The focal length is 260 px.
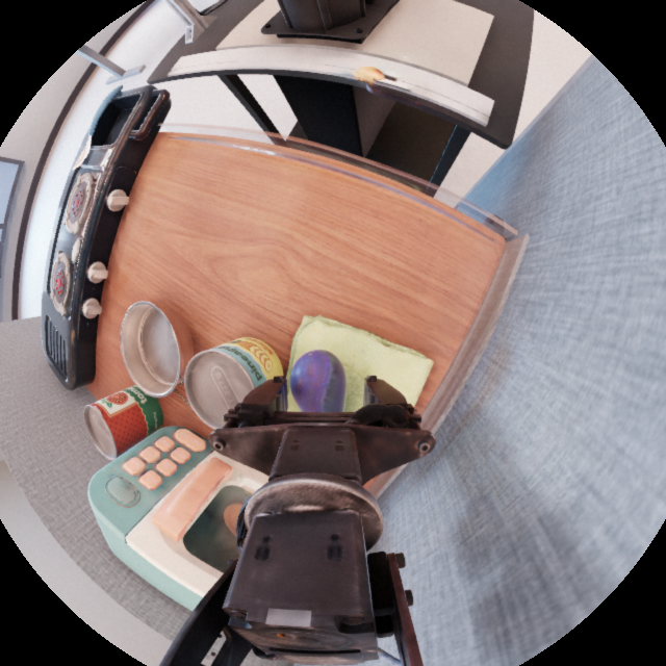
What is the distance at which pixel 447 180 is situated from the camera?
29.76 inches

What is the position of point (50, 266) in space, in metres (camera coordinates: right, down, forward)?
(-0.429, -0.100, 0.222)

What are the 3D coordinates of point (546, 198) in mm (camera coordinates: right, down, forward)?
(172, -108, 142)

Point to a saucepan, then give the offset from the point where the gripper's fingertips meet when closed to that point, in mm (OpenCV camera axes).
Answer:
[161, 334], offset (-178, -39, 70)

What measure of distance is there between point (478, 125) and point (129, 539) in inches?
17.50

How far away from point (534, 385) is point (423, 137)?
0.789 m

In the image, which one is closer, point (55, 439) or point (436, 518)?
point (436, 518)

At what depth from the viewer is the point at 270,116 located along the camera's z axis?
0.810 meters

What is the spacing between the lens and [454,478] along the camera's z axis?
13.4cm

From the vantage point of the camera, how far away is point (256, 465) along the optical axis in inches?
4.17

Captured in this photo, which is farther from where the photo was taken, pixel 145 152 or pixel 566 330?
pixel 145 152

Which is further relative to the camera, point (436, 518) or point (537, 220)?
point (537, 220)

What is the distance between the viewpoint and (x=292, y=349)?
212 mm

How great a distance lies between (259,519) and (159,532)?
0.544 ft

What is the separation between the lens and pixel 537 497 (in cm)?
6.7

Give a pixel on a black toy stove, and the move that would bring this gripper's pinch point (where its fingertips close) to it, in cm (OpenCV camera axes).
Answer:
[85, 188], offset (-30.5, -22.1, 1.8)

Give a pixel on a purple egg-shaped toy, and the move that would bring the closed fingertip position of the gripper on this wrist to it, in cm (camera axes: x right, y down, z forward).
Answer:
[324,370], offset (-0.1, -1.6, -0.1)

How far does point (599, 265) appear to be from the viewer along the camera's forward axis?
7.7 centimetres

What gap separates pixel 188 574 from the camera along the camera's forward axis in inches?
4.16

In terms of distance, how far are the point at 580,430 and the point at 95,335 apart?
18.45 inches
